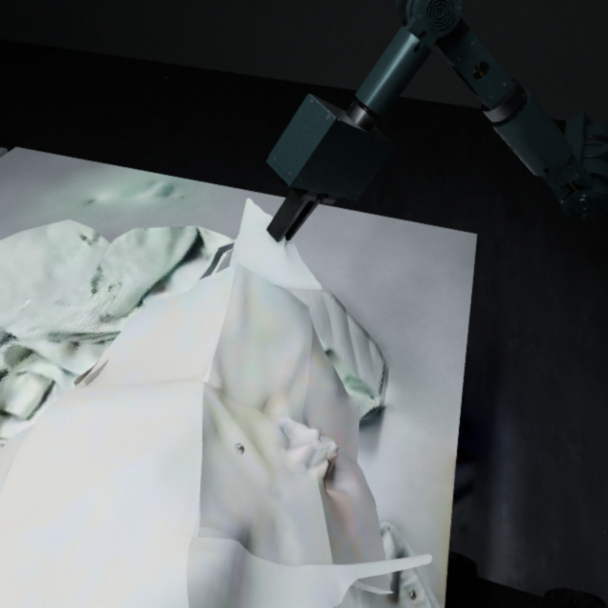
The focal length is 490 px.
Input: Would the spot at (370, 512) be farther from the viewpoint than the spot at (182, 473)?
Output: yes
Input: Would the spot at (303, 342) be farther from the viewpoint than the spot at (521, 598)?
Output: no
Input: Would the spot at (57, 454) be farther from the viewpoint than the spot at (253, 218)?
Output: no
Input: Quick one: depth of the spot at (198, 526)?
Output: 14in
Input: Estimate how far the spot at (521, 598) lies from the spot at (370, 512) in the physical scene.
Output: 38in
